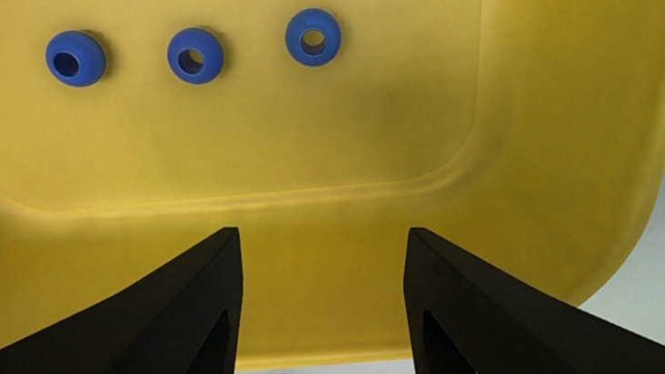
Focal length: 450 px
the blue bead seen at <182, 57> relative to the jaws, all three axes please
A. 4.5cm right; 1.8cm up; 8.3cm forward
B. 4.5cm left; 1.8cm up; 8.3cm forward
B. 4.5cm left; 1.8cm up; 8.3cm forward
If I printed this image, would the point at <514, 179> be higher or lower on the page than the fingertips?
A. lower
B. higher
B. higher
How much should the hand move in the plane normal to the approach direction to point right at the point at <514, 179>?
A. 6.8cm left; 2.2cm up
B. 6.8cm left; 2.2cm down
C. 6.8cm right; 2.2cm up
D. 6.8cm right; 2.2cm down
D. 6.8cm right; 2.2cm down
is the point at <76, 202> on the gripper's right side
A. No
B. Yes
A. No
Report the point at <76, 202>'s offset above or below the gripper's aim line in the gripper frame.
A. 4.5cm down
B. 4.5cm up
A. 4.5cm down
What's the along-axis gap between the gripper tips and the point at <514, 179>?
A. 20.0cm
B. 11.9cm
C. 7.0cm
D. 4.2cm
C. 7.0cm
